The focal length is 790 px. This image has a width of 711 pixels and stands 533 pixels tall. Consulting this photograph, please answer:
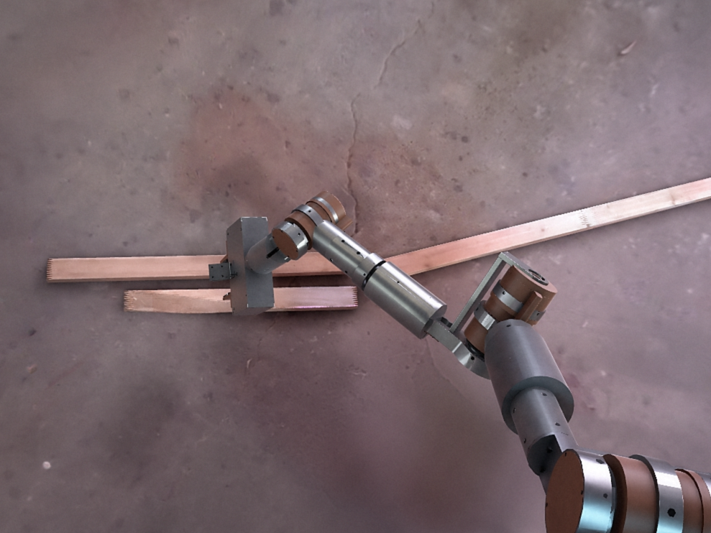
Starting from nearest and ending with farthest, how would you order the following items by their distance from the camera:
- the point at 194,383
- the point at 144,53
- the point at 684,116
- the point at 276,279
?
the point at 194,383, the point at 276,279, the point at 144,53, the point at 684,116

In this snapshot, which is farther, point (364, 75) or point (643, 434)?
point (364, 75)

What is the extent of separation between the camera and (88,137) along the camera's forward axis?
1510 millimetres

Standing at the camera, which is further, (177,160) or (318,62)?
(318,62)

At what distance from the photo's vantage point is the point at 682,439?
4.823 ft

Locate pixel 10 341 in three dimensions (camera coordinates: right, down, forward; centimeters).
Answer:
(-58.9, 12.8, 135.2)

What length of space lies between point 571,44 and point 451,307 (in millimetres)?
704

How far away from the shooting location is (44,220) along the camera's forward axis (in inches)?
56.60

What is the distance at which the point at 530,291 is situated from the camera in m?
0.96

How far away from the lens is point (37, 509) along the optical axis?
4.151 ft

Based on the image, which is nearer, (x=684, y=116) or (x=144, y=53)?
(x=144, y=53)

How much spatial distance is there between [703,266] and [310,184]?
81.3 centimetres

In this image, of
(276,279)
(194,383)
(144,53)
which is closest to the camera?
(194,383)

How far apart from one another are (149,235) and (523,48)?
35.70 inches

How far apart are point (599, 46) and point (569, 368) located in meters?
0.76

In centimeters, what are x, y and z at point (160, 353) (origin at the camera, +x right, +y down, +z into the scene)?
(-34.0, 15.1, 138.4)

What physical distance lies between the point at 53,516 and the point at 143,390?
240 mm

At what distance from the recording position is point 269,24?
5.463 ft

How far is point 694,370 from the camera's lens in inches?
60.04

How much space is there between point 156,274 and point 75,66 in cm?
47.7

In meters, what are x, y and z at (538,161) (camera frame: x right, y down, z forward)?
(0.380, -0.217, 1.644)

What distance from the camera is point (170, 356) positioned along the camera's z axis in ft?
4.54

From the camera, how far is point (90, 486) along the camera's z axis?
128.9 cm
